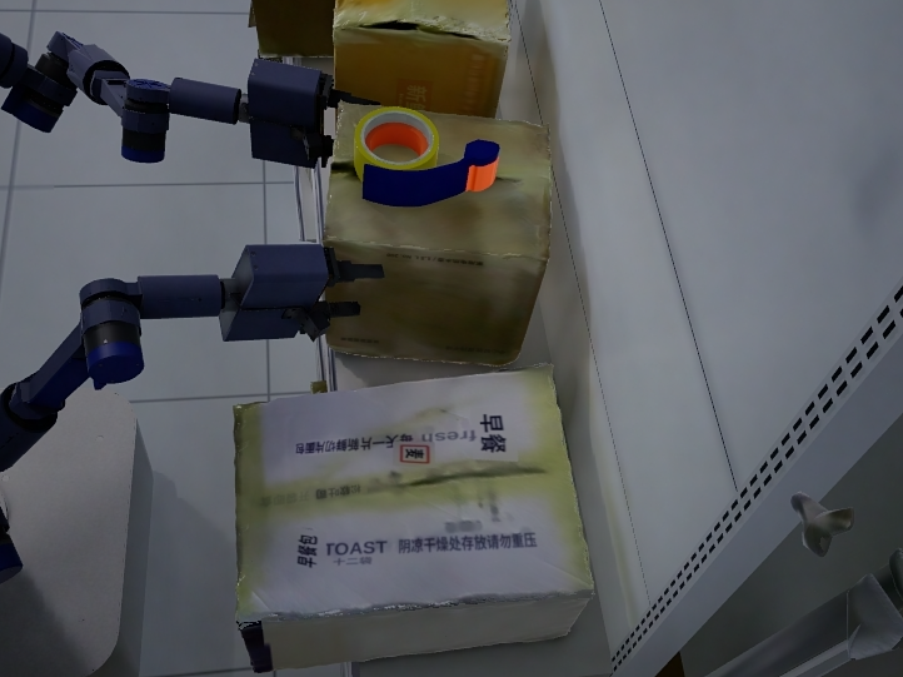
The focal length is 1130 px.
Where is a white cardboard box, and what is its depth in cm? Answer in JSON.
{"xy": [372, 478], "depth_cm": 125.4}
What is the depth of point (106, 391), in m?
2.14
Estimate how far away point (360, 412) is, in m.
1.30
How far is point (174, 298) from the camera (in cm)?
119.4
